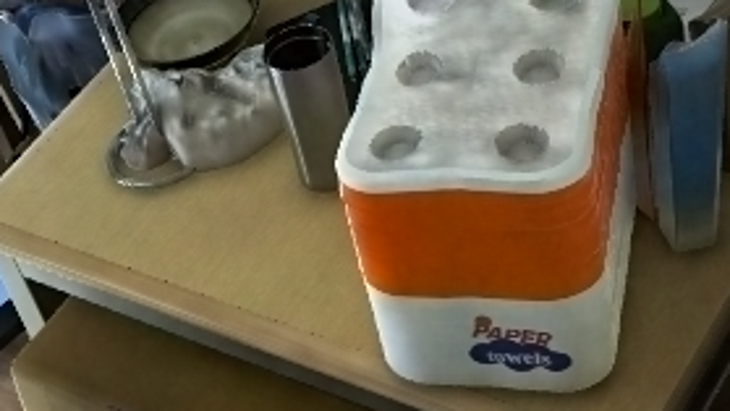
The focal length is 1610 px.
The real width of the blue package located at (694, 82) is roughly 0.06 m.
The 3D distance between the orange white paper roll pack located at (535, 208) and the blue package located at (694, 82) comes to 0.23 m.
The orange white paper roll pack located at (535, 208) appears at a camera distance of 1.39 m.
